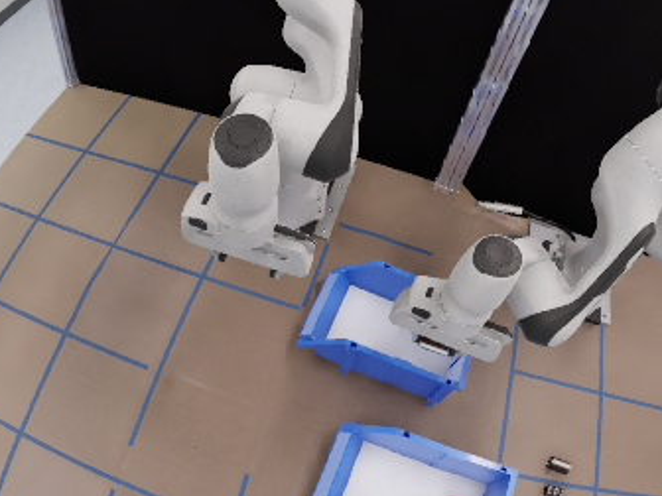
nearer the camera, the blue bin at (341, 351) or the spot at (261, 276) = blue bin at (341, 351)
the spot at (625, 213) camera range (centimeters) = 62
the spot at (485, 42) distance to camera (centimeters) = 105
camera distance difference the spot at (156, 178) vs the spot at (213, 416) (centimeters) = 30
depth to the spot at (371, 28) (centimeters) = 111
